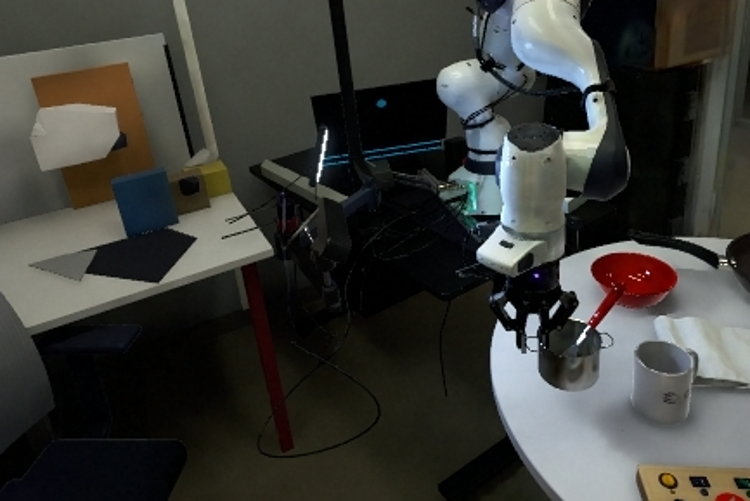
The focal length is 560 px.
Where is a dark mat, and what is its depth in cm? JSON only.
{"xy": [167, 245], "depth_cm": 158.3}
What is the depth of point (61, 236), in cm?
172.4
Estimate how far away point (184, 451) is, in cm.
132.5
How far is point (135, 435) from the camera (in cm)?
192.1
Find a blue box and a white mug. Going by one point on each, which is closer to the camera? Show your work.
Blue box: pixel (142, 203), depth ≈ 165.6 cm
White mug: pixel (652, 357), depth ≈ 90.3 cm
Depths: 90.3 < 165.6
Closer: white mug
